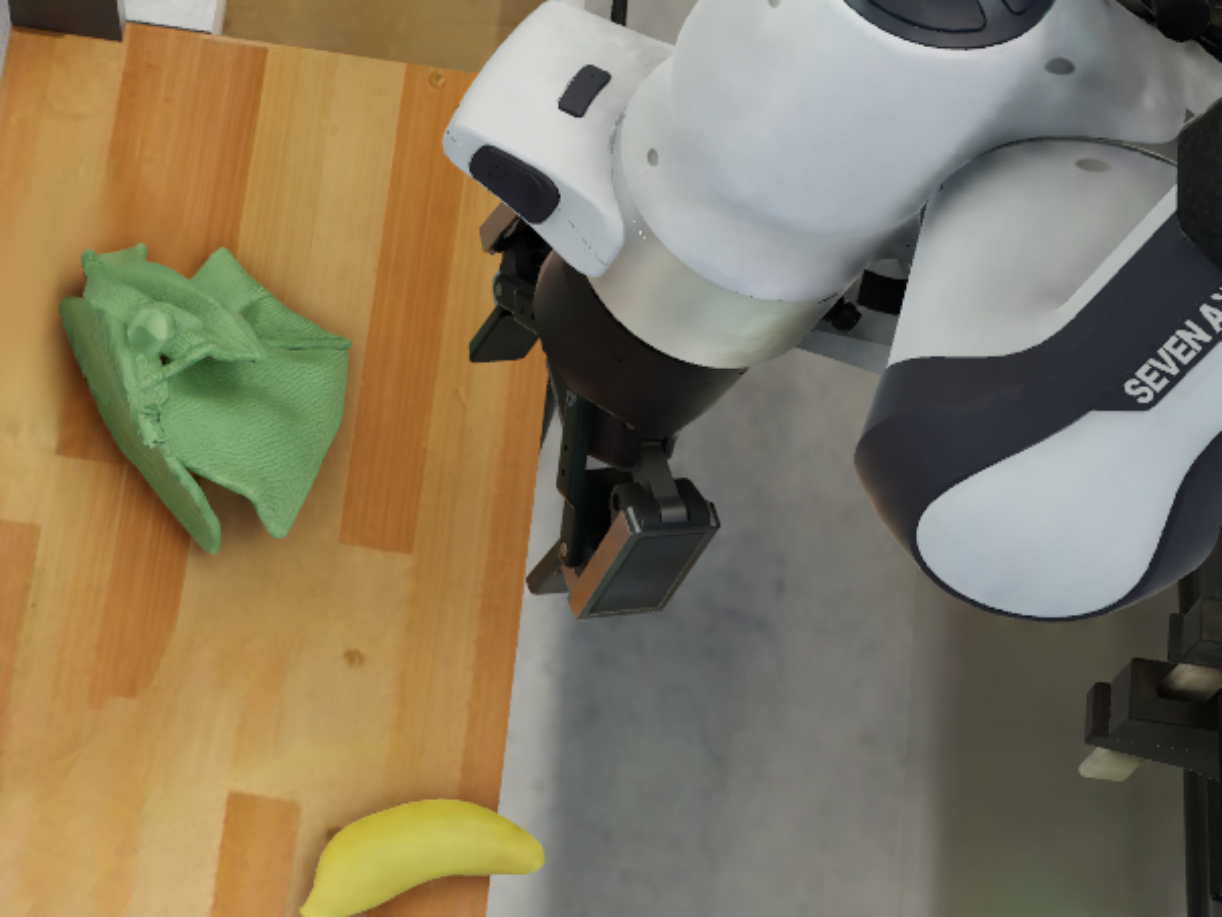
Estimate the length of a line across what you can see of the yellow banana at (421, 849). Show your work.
Actual span ≈ 8.2 cm
Endpoints: (316, 874), (519, 826)
Span in the image = sqrt((519 - 316)^2 + (874 - 826)^2) = 209 px
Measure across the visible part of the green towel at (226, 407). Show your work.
Actual span ≈ 12.5 cm
Endpoints: (74, 295), (317, 474)
Span in the image = sqrt((317 - 74)^2 + (474 - 295)^2) = 302 px
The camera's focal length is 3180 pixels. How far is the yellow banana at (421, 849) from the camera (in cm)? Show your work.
Distance from the camera = focal length * actual span / span in the image = 3180 * 8.2 / 209 = 124.8 cm
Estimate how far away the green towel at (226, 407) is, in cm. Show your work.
Distance from the camera = focal length * actual span / span in the image = 3180 * 12.5 / 302 = 131.6 cm
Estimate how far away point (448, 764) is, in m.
1.262
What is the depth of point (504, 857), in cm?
123.0
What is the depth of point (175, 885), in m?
1.235
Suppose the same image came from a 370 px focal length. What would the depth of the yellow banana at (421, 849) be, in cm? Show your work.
Distance from the camera = focal length * actual span / span in the image = 370 * 8.2 / 209 = 14.5 cm
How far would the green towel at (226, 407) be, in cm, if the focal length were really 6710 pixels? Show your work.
Distance from the camera = focal length * actual span / span in the image = 6710 * 12.5 / 302 = 277.7 cm
